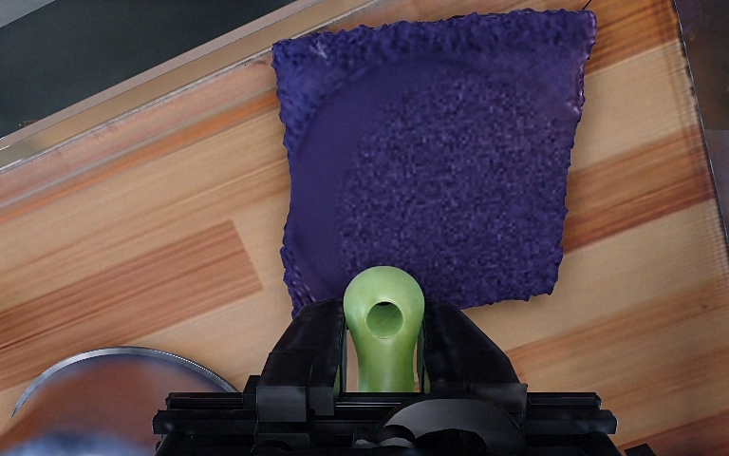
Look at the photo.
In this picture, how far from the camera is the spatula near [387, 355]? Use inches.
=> Depth: 4.9 in.
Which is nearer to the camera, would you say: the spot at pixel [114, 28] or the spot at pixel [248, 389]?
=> The spot at pixel [248, 389] is the nearer one.
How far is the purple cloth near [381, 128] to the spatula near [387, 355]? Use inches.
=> 2.8 in or so.
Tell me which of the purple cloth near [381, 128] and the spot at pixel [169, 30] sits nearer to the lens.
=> It's the purple cloth near [381, 128].
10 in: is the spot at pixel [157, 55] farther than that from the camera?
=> yes
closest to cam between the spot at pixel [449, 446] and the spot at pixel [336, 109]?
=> Looks like the spot at pixel [449, 446].
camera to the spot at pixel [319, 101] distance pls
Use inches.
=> Looks like 5.6 in.
